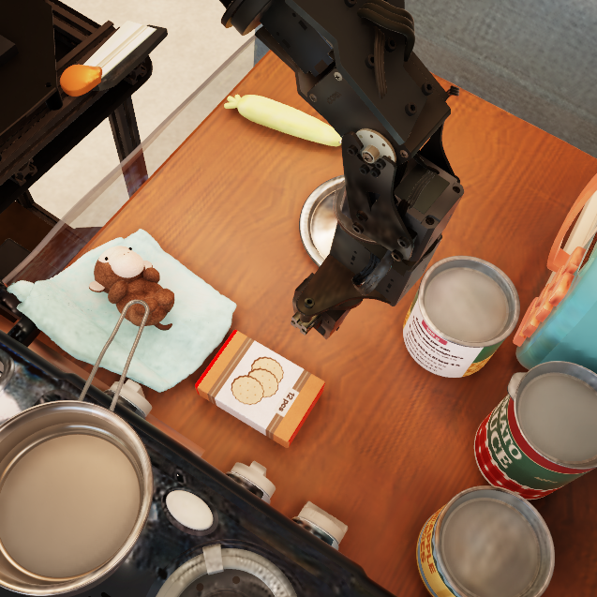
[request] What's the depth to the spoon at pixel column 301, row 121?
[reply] Relative to the camera, the spoon at pixel column 301, row 121 sits at a depth of 567 mm.
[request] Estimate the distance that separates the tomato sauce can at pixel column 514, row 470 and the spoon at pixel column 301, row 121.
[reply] The vector from the tomato sauce can at pixel column 514, row 470 to the spoon at pixel column 301, row 121 has a length of 309 mm.
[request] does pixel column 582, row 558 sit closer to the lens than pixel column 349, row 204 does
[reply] no
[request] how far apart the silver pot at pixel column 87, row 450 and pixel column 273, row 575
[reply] The silver pot at pixel column 87, row 450 and pixel column 273, row 575 are 124 mm apart.
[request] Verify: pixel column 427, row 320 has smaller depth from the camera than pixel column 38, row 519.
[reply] no
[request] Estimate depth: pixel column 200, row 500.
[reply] The z-distance from the camera to pixel column 200, row 500 is 402 mm.
